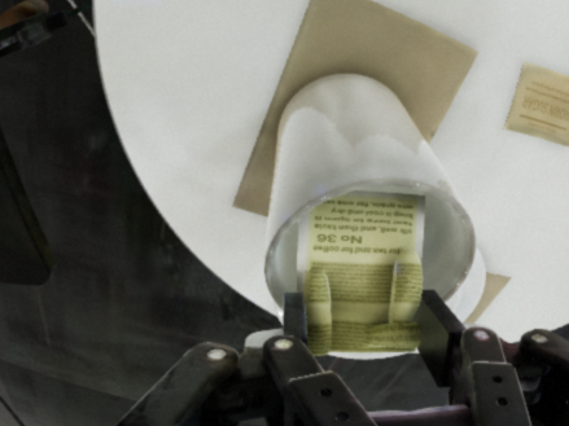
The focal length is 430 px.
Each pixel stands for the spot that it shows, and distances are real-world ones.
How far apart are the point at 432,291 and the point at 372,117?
8.3cm

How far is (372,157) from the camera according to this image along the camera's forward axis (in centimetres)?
16.1

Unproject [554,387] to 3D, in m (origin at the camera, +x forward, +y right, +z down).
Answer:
(0.108, 0.083, 0.054)

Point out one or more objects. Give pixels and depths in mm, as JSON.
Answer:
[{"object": "small brown packet", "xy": [545, 114], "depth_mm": 259}]

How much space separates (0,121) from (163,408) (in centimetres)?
125.3

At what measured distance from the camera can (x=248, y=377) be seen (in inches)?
4.36

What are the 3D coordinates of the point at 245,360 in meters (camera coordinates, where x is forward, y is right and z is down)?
(0.119, -0.011, 0.042)

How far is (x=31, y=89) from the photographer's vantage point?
97.2 centimetres

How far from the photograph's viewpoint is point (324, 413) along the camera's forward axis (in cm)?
8.2

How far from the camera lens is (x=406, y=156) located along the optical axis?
0.164 metres

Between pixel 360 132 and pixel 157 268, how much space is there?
127.7 centimetres

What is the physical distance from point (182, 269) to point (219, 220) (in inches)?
42.76

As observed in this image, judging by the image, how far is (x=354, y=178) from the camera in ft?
0.501

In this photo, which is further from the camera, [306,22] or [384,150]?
[306,22]

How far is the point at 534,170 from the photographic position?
0.951ft

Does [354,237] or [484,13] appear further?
[484,13]

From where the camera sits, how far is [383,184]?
0.149m
